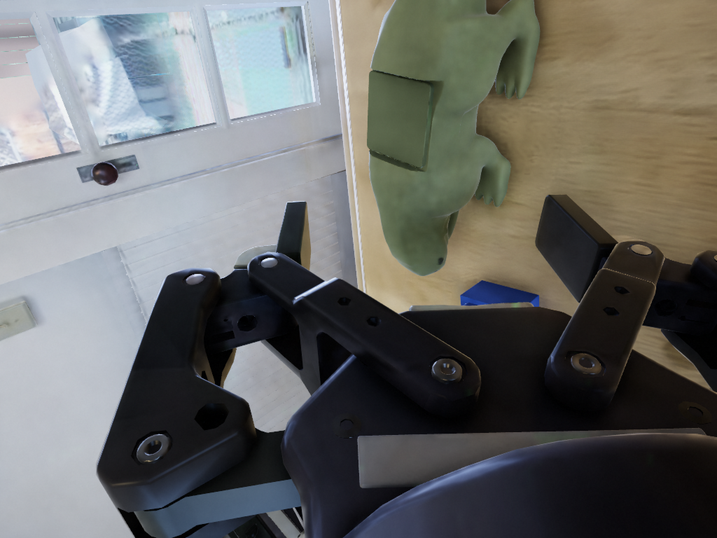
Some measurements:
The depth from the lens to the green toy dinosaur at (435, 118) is 0.15 metres.
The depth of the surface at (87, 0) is 0.94 metres.
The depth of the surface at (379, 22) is 0.21 metres.
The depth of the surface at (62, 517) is 1.25 metres.
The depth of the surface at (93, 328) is 1.15 metres.
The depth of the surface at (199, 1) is 1.09 metres.
